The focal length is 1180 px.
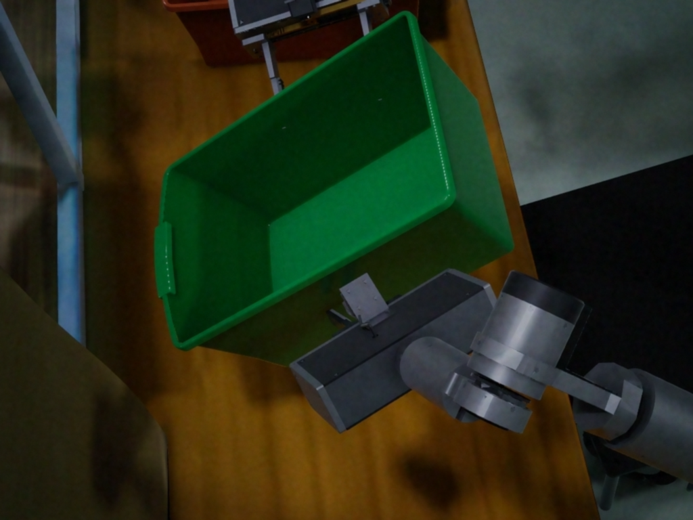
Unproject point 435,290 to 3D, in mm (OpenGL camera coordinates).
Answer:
(73, -25, -961)

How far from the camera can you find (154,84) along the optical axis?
1561mm

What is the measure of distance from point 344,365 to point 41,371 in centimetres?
28.2

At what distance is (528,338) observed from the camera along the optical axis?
0.761m

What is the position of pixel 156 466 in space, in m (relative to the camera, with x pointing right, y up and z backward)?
(-0.198, -0.215, -1.229)

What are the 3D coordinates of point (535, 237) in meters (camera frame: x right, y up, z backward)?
(0.317, 0.037, -1.975)

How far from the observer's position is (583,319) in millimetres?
797

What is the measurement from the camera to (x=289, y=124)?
118.5cm

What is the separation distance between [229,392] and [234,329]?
22.6 cm

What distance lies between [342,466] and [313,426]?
57 mm

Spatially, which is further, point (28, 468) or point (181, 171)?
point (181, 171)

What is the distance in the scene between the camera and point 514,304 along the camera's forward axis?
2.519 feet

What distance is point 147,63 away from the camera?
158.1 cm

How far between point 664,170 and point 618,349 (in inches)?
14.09

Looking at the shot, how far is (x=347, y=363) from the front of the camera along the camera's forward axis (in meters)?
0.907

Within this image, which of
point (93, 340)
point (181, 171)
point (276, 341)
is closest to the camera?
point (276, 341)

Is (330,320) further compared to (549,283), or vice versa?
(549,283)

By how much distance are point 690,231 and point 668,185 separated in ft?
0.315

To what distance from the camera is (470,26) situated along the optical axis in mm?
1559

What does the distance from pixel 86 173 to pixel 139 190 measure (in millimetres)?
78

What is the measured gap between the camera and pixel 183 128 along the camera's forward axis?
1.516 m

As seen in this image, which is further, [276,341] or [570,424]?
[570,424]

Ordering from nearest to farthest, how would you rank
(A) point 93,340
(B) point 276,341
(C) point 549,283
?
(B) point 276,341, (A) point 93,340, (C) point 549,283
